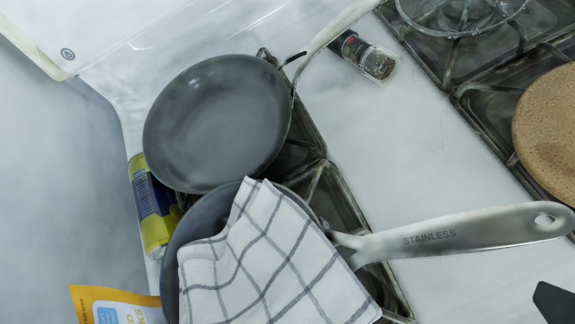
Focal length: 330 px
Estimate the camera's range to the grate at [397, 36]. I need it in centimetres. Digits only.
49

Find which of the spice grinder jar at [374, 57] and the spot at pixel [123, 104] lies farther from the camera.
spot at pixel [123, 104]

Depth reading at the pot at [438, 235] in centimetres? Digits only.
24

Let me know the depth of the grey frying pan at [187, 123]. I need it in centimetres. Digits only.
49

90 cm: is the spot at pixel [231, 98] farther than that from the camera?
nope

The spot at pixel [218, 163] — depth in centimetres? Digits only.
44

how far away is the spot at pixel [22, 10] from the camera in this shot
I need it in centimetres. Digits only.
41

